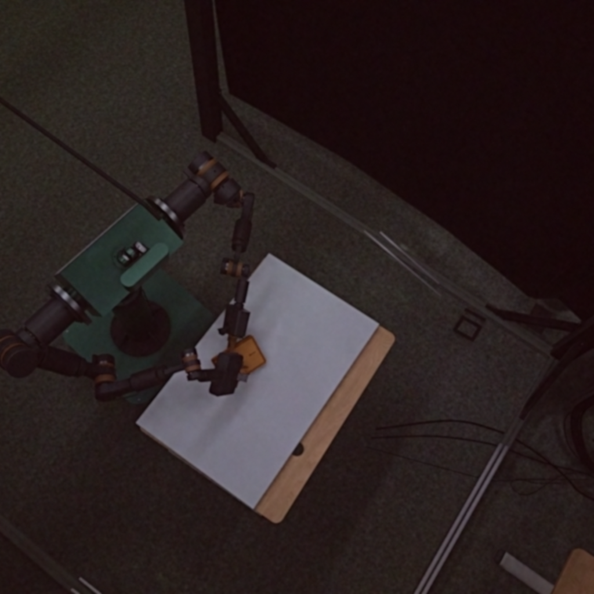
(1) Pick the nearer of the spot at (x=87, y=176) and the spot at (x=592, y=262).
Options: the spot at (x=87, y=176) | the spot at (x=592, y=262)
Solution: the spot at (x=592, y=262)
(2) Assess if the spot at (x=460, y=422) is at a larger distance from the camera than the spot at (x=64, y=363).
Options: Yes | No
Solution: Yes
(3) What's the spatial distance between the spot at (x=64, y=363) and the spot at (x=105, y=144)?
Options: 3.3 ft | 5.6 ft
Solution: 5.6 ft
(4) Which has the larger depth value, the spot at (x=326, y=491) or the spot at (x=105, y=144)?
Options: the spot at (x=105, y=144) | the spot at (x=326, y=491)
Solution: the spot at (x=105, y=144)
